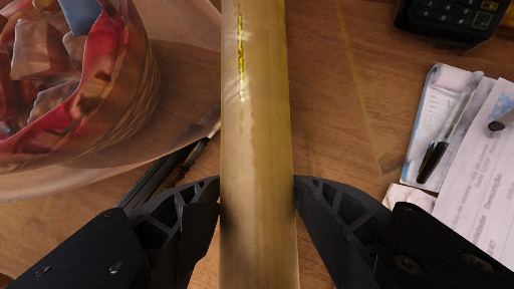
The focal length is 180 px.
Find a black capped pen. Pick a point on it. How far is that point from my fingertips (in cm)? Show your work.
Where the fingertips would meet: at (256, 186), depth ≈ 12.0 cm
Black capped pen: at (452, 121), depth ≈ 15.8 cm
Ahead = object depth − fingertip depth = 15.8 − 12.0 = 3.8 cm
Right of the fingertips ≈ 16.8 cm
Down from the fingertips ≈ -4.7 cm
Distance = √(ahead² + right² + down²) = √(3.8² + 16.8² + (-4.7)²) = 17.9 cm
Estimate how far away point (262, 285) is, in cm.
8.2
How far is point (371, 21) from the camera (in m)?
0.193
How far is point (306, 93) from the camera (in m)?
0.189
